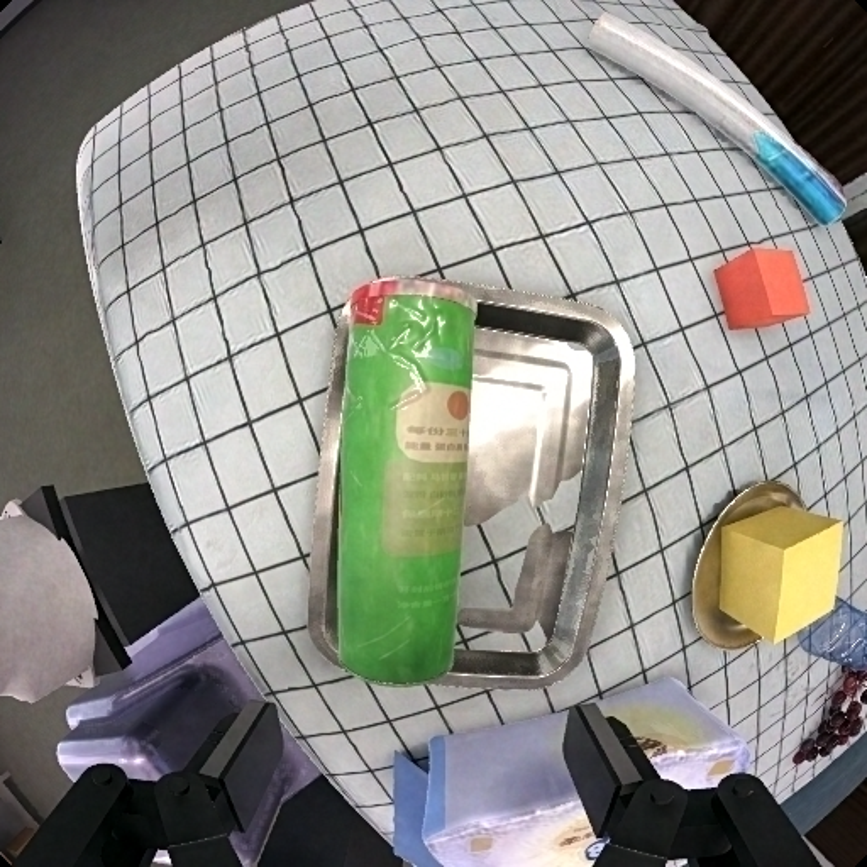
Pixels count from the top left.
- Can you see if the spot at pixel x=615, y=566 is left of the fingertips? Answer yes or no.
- no
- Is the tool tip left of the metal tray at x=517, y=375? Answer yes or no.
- yes
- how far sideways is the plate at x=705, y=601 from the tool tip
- Estimate: 21.0 cm right.
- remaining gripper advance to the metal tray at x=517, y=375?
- I'd say 14.9 cm.
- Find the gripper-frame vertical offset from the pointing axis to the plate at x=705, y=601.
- Go 4.0 cm down.
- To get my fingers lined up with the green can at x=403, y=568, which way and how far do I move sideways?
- It's 1.0 cm left.
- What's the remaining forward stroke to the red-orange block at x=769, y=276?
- About 9.9 cm.
